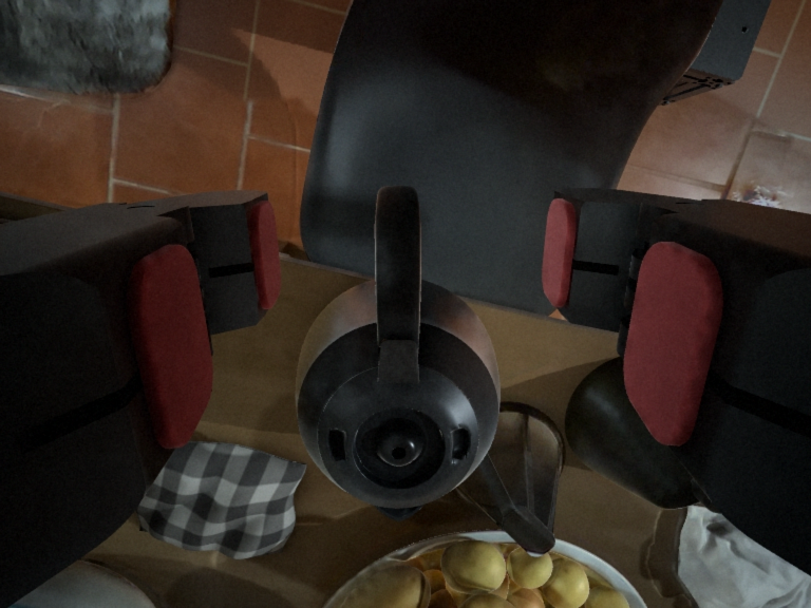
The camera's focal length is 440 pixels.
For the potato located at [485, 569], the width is 0.051 metres.
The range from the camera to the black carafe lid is 0.231 metres.
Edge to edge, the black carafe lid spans 0.086 metres.
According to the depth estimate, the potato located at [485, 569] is 0.337 metres from the camera.
